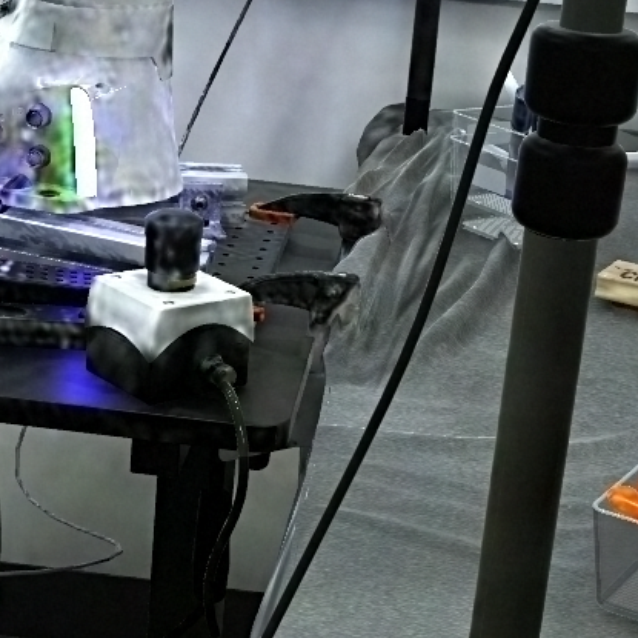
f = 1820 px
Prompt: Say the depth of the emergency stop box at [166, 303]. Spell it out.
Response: One thousand one hundred five millimetres.

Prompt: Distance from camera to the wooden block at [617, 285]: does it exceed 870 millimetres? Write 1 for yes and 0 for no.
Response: 1

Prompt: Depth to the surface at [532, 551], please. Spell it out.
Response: Five hundred seventy-four millimetres.

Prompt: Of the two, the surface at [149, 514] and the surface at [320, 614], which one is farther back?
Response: The surface at [149, 514].

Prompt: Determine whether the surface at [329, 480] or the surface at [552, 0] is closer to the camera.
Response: The surface at [329, 480].

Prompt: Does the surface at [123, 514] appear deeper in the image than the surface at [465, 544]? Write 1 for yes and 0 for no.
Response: 1

